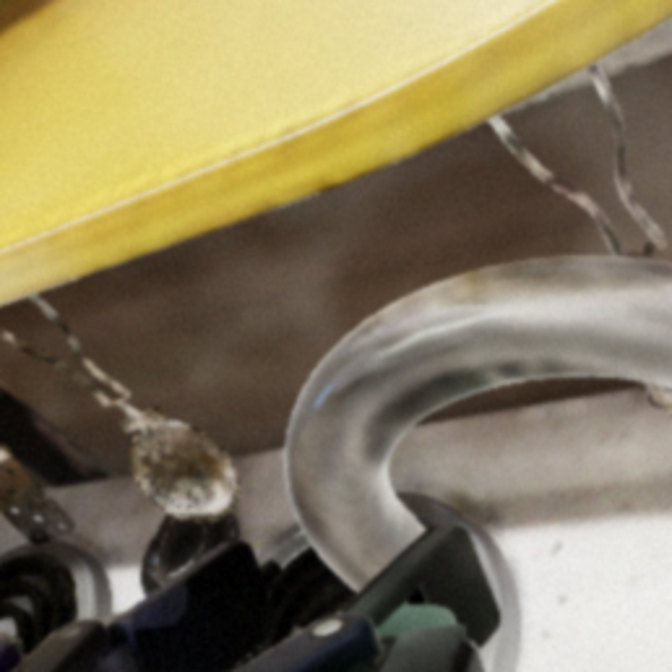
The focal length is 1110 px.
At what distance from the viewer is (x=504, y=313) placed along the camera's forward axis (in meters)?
0.17

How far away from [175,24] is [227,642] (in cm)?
11.8

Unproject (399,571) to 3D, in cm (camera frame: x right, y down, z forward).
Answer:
(1.0, 3.9, 18.2)

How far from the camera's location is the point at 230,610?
220 millimetres

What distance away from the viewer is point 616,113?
249 mm

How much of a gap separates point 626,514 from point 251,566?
0.604 ft

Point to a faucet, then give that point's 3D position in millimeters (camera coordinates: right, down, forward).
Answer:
[634,321], at (43, -2, 166)

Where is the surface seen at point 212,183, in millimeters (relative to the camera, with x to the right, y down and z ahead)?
(-15, -18, 136)

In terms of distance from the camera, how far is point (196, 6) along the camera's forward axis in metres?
0.17

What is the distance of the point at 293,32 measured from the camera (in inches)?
5.73

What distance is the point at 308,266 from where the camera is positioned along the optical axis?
39.4cm

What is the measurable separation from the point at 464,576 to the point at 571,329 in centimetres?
5.1

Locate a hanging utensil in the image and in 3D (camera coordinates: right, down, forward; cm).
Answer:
[199, 483], at (-5.2, 5.6, 41.3)

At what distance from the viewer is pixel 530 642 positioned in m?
0.36

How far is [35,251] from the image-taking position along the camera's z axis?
156mm

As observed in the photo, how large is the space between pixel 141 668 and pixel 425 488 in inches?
9.52
